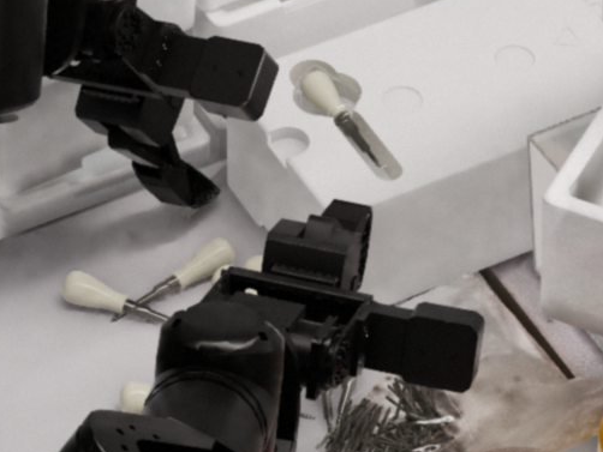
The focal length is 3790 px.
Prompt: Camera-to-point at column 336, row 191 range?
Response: The point at column 336, row 191 has a depth from the camera of 8.6 ft.

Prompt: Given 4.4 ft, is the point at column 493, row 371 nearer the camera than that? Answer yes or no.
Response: No.

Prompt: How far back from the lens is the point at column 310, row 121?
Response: From the look of it, the point at column 310, row 121 is 8.8 ft from the camera.

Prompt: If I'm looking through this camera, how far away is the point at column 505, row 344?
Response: The camera sees the point at column 505, row 344 at a depth of 8.6 ft.

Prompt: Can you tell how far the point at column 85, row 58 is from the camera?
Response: The point at column 85, row 58 is at a depth of 8.3 ft.

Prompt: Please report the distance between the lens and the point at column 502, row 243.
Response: From the lens, the point at column 502, row 243 is about 8.9 ft away.

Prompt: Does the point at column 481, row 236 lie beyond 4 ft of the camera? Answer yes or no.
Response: Yes.

